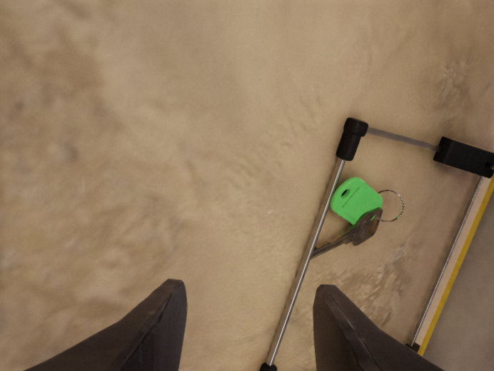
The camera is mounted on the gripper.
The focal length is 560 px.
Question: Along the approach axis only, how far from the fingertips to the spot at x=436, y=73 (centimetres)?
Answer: About 17.7 cm, forward only.

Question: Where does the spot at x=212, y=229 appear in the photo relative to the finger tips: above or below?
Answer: The spot at x=212, y=229 appears above the finger tips in the photo.

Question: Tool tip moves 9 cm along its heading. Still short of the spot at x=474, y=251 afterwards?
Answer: Yes.

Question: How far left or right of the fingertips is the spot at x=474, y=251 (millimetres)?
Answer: Looks like 133 mm to the right.

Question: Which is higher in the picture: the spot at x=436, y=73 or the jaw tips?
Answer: In the picture, the spot at x=436, y=73 appears higher than the jaw tips.

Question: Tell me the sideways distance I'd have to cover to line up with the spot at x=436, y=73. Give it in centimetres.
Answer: 9.3 cm to the right, approximately.

